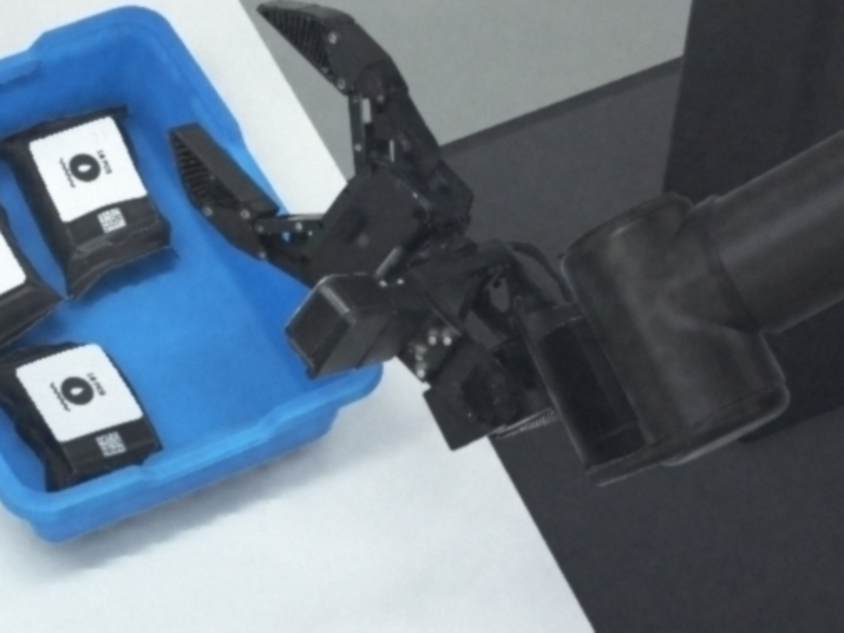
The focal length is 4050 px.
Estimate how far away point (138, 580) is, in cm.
232.0
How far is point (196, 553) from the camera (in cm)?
233.2
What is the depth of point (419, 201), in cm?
209.6
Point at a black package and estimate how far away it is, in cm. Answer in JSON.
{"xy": [72, 213], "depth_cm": 242.8}
